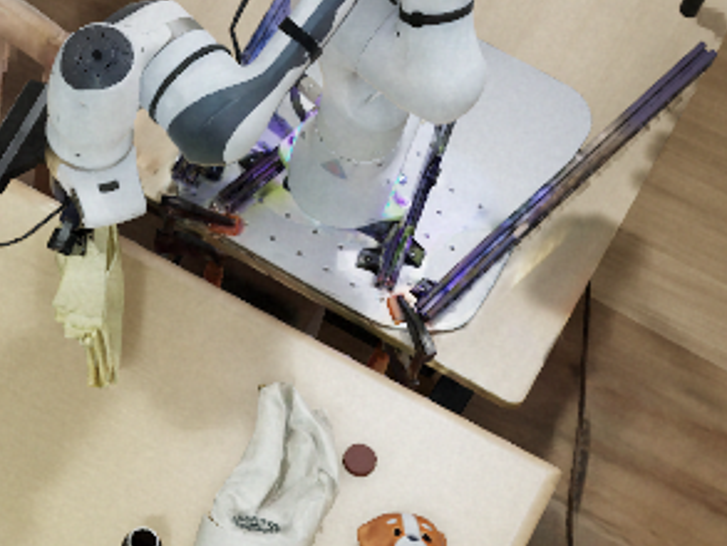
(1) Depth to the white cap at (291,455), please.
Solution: 235cm
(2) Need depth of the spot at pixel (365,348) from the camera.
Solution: 334cm
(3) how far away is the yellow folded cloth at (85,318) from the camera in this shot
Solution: 212cm
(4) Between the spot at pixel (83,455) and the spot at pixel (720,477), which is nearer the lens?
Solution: the spot at pixel (83,455)
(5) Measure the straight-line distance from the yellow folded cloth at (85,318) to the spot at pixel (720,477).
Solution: 154cm
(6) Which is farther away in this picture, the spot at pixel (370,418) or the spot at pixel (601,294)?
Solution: the spot at pixel (601,294)
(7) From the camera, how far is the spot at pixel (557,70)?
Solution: 278cm
